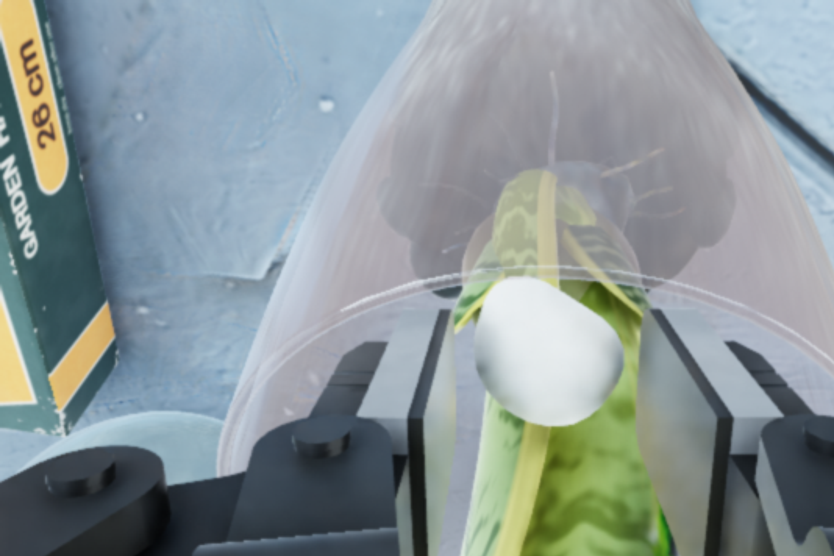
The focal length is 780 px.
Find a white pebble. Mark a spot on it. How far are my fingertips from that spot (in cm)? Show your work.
Where the fingertips would meet: pixel (549, 390), depth ≈ 10.8 cm
White pebble: pixel (544, 345), depth ≈ 10.5 cm
Ahead = object depth − fingertip depth = 10.5 − 10.8 = -0.3 cm
Right of the fingertips ≈ -0.1 cm
Down from the fingertips ≈ -0.6 cm
Straight-line distance = √(ahead² + right² + down²) = √((-0.3)² + (-0.1)² + (-0.6)²) = 0.7 cm
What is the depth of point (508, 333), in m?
0.11
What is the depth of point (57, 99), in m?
0.28
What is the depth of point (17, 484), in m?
0.06
